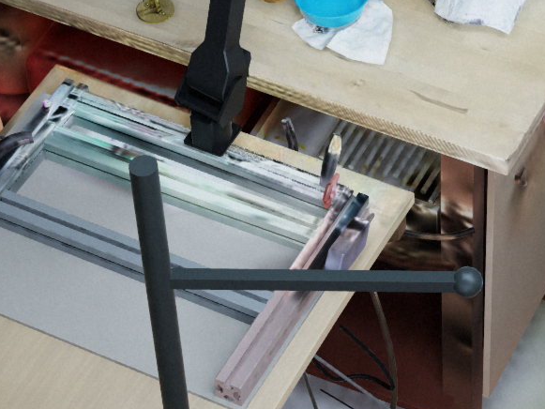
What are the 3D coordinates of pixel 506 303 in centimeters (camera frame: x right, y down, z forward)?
(39.1, 16.6, 396.5)

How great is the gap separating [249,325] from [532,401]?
3.571 feet

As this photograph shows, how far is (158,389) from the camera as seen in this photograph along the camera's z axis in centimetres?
321.9

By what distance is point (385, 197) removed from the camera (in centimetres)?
342.7

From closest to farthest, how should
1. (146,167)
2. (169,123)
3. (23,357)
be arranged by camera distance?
(146,167)
(23,357)
(169,123)

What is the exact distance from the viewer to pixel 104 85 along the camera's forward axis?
11.851 feet

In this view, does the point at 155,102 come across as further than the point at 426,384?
No

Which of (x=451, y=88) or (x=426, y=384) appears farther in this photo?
(x=426, y=384)

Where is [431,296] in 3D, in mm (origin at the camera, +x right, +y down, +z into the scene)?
(282, 164, 4218)

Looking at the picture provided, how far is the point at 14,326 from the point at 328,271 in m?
0.740

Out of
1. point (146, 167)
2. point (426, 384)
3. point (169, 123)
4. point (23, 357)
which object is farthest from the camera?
point (426, 384)

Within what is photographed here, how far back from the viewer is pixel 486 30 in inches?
140.81

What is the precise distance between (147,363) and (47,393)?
0.466 feet

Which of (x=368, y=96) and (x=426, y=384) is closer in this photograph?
(x=368, y=96)

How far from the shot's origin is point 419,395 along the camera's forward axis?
160.41 inches

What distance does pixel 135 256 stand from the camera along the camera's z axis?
331.8cm

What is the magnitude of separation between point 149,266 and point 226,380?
0.514 m

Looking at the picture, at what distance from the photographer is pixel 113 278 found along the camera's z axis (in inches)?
131.73

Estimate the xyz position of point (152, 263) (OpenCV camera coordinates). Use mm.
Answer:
(-136, 66, 2679)

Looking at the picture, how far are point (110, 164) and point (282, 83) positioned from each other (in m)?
0.292

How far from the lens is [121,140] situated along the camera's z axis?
3516 millimetres

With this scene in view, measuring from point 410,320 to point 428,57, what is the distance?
76.8 cm

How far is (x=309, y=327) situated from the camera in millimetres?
3275
